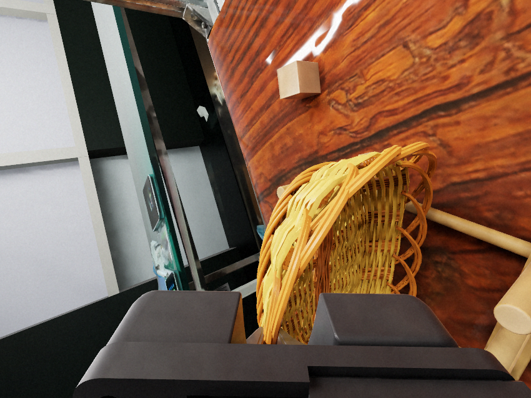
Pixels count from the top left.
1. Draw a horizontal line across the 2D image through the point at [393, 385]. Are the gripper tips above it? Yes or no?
Yes.
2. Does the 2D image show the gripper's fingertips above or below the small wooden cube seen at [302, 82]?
Below.
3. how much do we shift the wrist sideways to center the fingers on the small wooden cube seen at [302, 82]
Right: 0.032 meters.
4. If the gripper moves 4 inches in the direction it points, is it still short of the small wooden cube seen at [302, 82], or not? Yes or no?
Yes.
